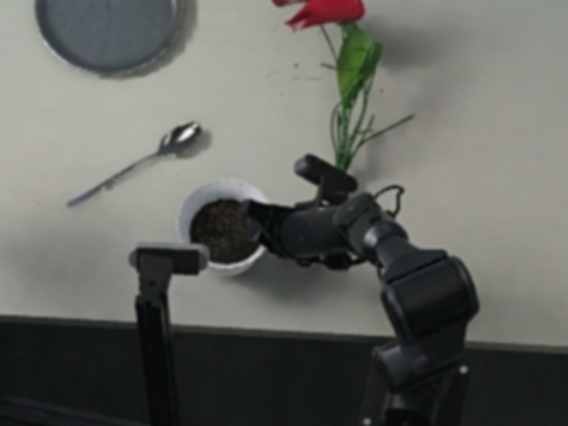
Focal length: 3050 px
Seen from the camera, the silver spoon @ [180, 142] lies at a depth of 13.0 feet.
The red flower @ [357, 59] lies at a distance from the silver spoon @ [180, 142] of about 0.8 feet.
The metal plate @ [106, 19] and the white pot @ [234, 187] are 1.1 feet apart.
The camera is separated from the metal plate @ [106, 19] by 13.3 feet.
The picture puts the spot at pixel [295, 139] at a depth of 13.1 feet.
